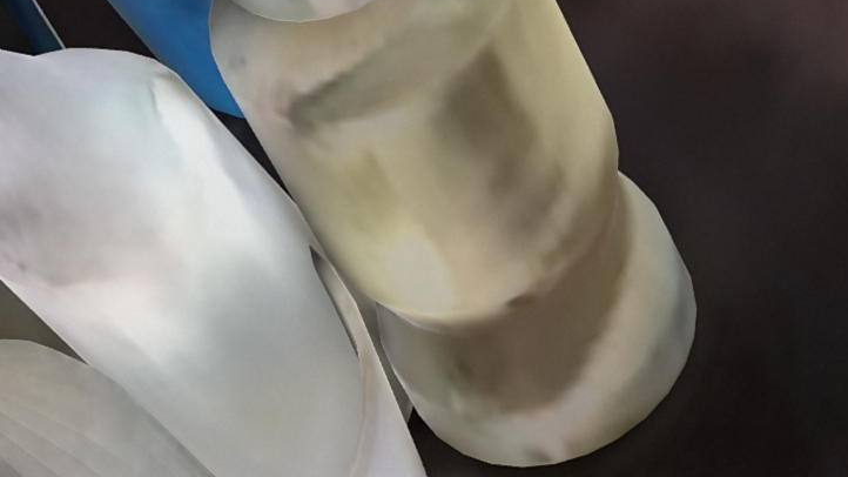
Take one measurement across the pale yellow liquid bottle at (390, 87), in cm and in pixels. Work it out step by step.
Physical span ~ 4.1 cm
Opposite edges: (265, 151), (557, 4)
Apparent span = sqrt((557 - 265)**2 + (151 - 4)**2) = 327 px
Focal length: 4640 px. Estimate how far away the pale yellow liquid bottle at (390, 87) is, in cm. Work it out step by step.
Distance from the camera = focal length * physical span / apparent span = 4640 * 4.1 / 327 = 58.2 cm
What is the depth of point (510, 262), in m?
0.589
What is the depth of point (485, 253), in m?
0.586
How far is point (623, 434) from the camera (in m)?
0.620
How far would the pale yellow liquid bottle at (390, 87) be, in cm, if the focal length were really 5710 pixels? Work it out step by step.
Distance from the camera = focal length * physical span / apparent span = 5710 * 4.1 / 327 = 71.6 cm
